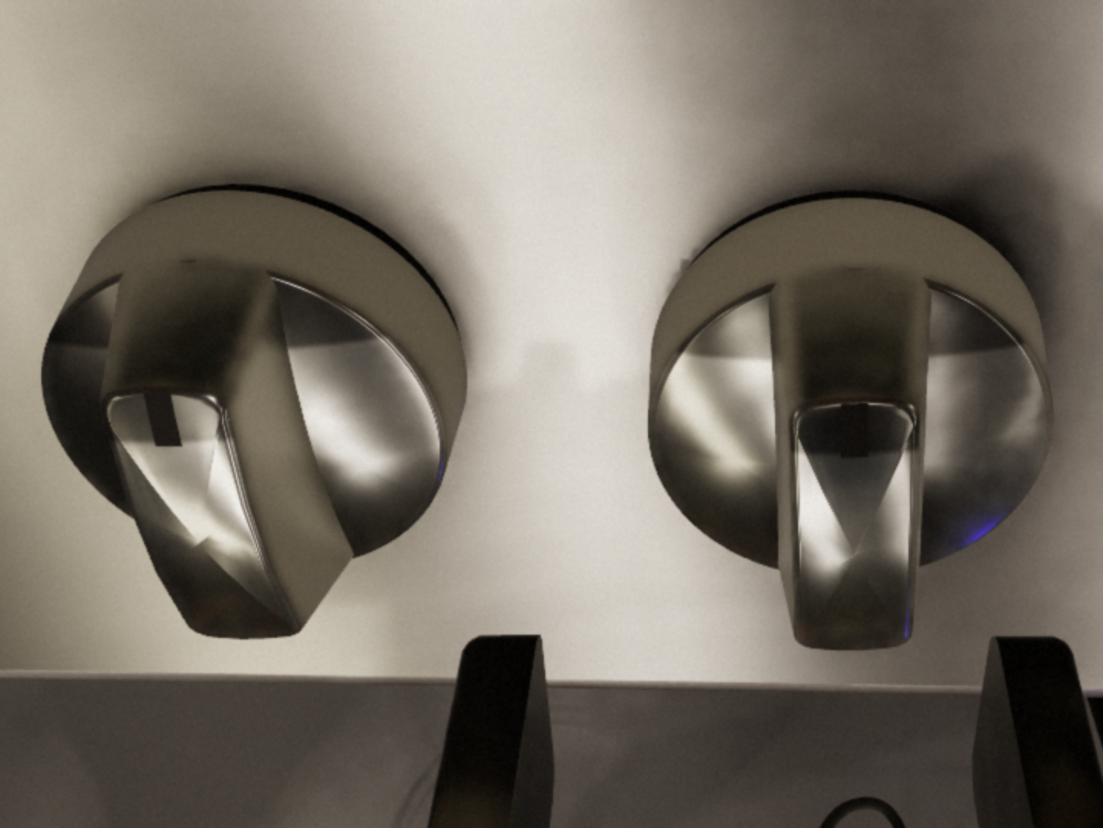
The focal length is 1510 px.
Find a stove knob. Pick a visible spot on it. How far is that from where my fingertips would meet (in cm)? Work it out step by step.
Where the fingertips would meet: pixel (764, 697), depth: about 14.2 cm
Stove knob: pixel (169, 396), depth: about 15.9 cm
Forward = object depth - fingertip depth = 15.9 - 14.2 = 1.7 cm
Right of the fingertips: about -6.2 cm
Down from the fingertips: about -2.9 cm
Straight-line distance = sqrt(forward^2 + right^2 + down^2) = sqrt(1.7^2 + (-6.2)^2 + (-2.9)^2) = 7.1 cm
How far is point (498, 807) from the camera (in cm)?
11.8
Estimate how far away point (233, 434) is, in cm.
16.2
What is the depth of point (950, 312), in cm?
16.9
